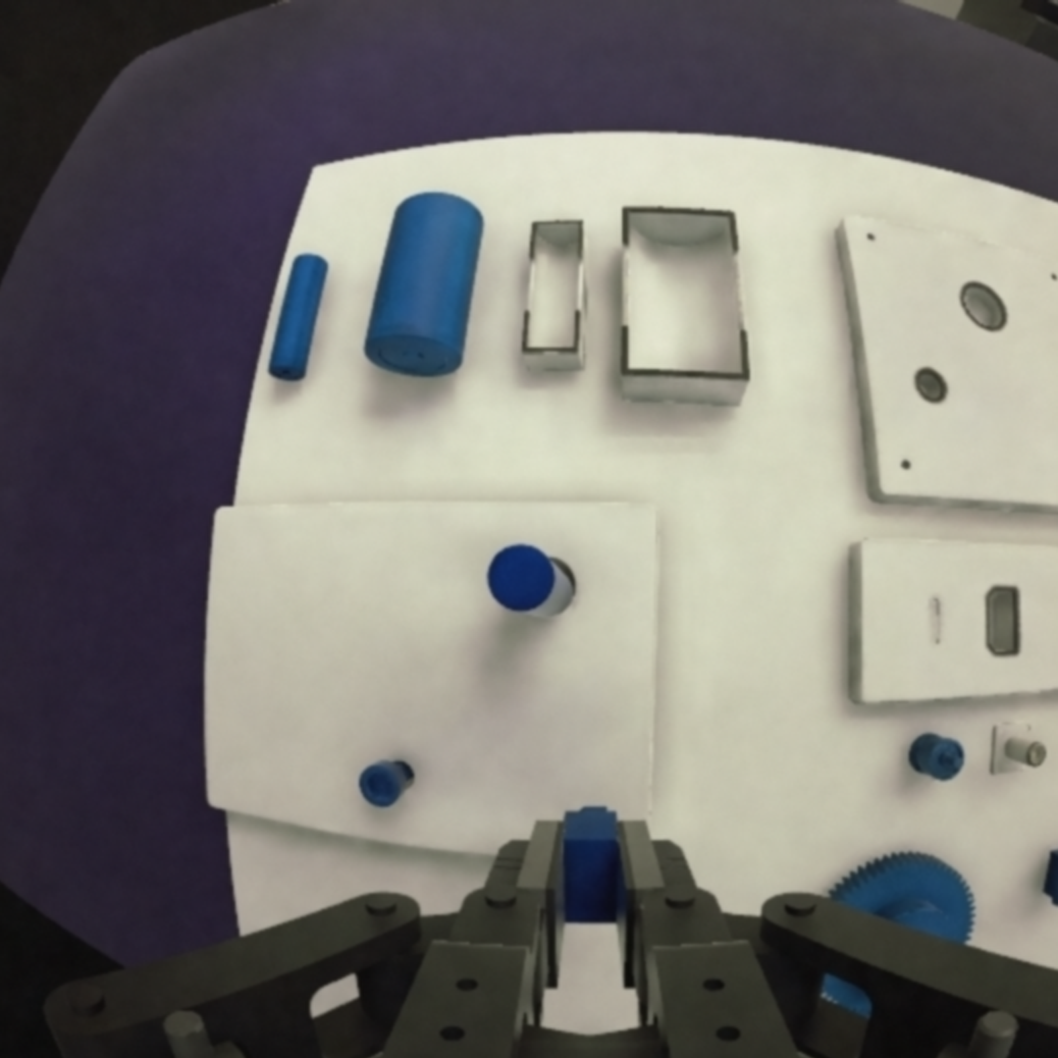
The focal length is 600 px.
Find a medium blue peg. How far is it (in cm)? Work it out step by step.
Position in the image: (525, 572)
Edge pixels: (504, 608), (551, 561)
Size in the image = √((551 - 504)² + (608 - 561)²) = 66 px
Actual size ≈ 1.5 cm
Depth = focal length · actual size / size in the image = 600 · 1.5 / 66 = 13.6 cm
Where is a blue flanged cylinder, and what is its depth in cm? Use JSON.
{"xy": [945, 760], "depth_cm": 15.6}
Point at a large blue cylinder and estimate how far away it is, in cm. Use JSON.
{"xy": [423, 315], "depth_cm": 16.7}
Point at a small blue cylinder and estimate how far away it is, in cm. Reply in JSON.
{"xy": [307, 271], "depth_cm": 19.2}
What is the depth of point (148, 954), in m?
0.18
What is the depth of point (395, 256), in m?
0.17
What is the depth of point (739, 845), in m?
0.17
